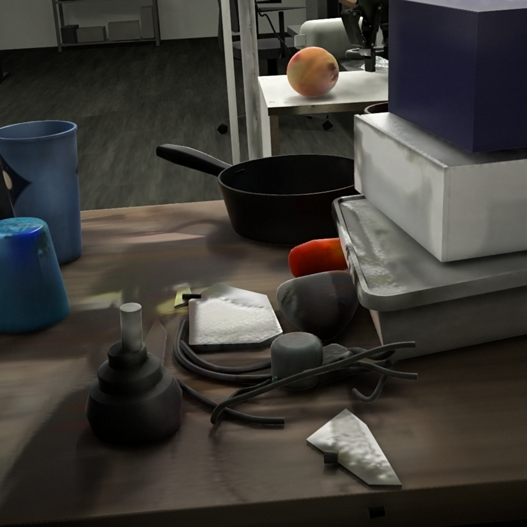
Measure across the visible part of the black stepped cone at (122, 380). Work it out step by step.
True span ≈ 5.4 cm
Endpoints: (87, 398), (160, 362)
Span in the image = sqrt((160 - 87)^2 + (398 - 362)^2) = 81 px
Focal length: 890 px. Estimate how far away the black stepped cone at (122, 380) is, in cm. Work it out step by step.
Distance from the camera = focal length * true span / span in the image = 890 * 5.4 / 81 = 59.3 cm
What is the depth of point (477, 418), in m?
0.600
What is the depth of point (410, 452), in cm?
56.6
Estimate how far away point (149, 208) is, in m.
1.096
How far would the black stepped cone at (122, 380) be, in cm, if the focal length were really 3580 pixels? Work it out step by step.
Distance from the camera = focal length * true span / span in the image = 3580 * 5.4 / 81 = 238.7 cm
